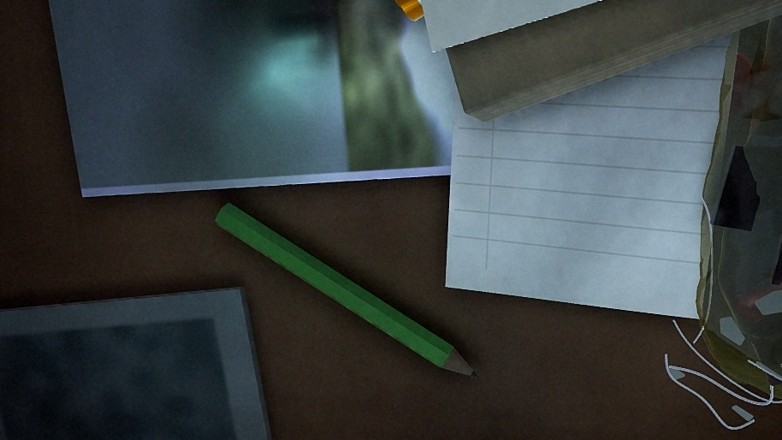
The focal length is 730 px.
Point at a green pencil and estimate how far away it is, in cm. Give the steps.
Position in the image: (234, 220)
Endpoints: (219, 211), (478, 377)
Size in the image = √((478 - 219)² + (377 - 211)²) = 308 px
Physical size ≈ 8.9 cm
Depth = focal length × physical size / size in the image = 730 × 8.9 / 308 = 21.1 cm
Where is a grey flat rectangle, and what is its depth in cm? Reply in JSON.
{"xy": [121, 431], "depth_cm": 23.8}
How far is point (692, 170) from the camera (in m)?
0.180
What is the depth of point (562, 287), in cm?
19.7
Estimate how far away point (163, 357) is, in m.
0.230
